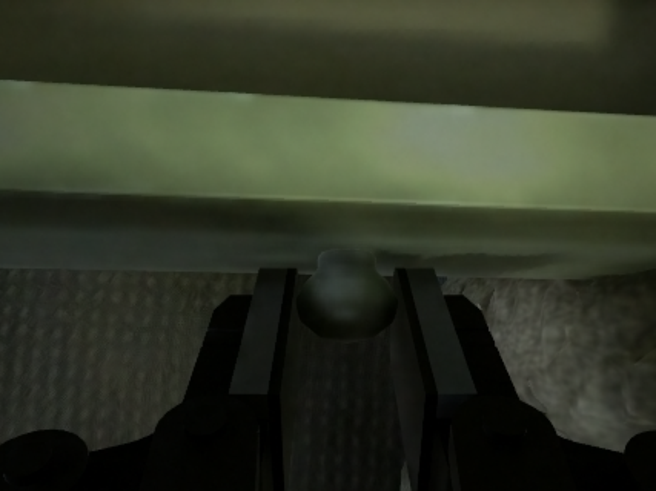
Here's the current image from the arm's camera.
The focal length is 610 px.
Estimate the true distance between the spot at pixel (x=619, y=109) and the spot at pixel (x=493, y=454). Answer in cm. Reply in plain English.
That's roughly 12.0 cm.

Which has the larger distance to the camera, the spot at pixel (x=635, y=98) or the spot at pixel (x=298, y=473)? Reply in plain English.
The spot at pixel (x=298, y=473).

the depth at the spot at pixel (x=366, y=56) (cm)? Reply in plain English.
Somewhere near 15.0 cm.

